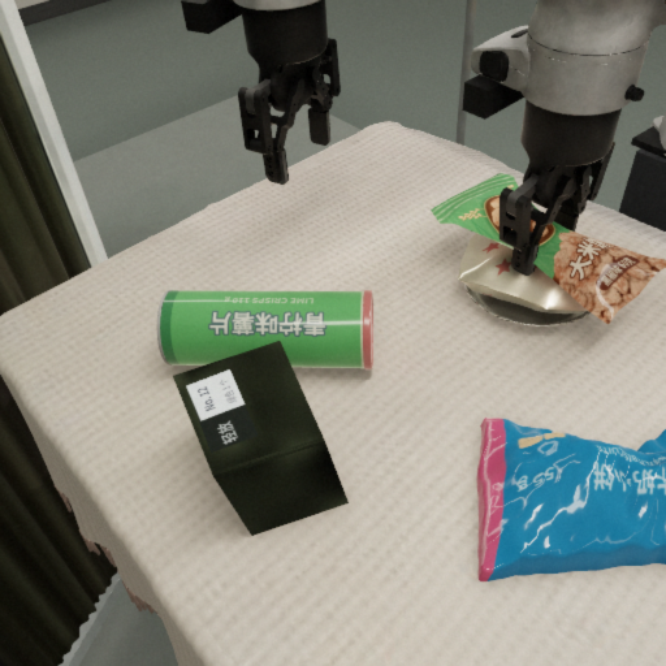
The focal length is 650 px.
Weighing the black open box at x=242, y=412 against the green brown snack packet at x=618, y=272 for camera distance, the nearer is the black open box.
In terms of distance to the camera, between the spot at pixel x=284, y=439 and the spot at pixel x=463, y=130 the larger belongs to the spot at pixel x=463, y=130.
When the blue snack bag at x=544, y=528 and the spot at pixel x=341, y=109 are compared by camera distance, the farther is the spot at pixel x=341, y=109.
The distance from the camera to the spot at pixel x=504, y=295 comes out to 25.3in.
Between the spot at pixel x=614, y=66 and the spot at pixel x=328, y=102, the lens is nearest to the spot at pixel x=614, y=66.
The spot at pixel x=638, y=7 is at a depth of 17.6in.
